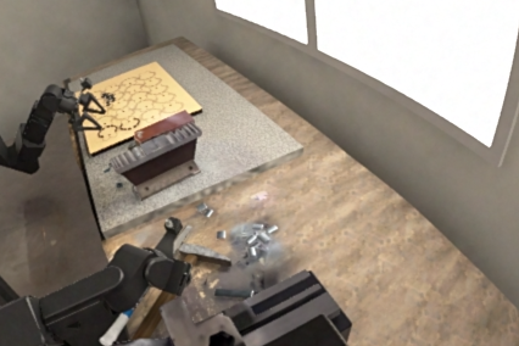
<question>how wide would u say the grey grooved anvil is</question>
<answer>13.9 centimeters.</answer>
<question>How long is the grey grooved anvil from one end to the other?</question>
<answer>21.0 centimeters.</answer>
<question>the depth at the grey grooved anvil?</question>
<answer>101.0 centimeters.</answer>
